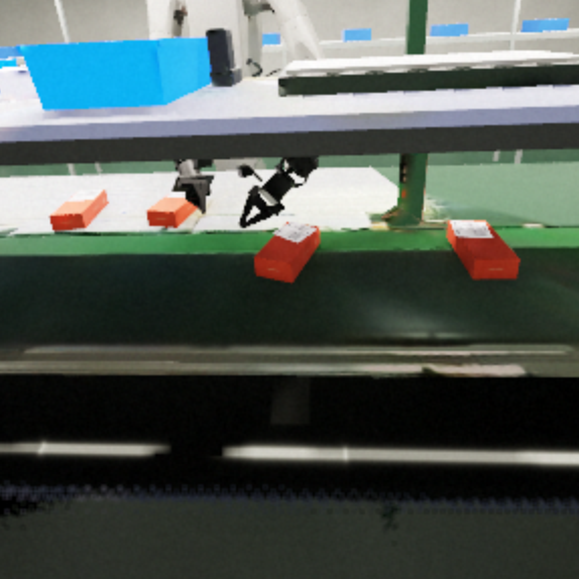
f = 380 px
Estimate the distance from the camera to the blue plastic bin located at [55, 65]. Round it.
21 in
How much distance separates the camera from the dark green tray located at [497, 75]? Round it.
21 in
I'm wondering how far the blue plastic bin located at [55, 65] is from the white rectangular panel located at [456, 63]. Round it.
26 in
camera to the white rectangular panel located at [456, 63] distance pls
Round it.
21 in
I need the actual distance from the surface at [214, 473] to the dark green tray located at [497, 75], not the on-screen one. Round it.
27 in
So how far away from us is the surface at [301, 331] in this picture? Round it.
30 in
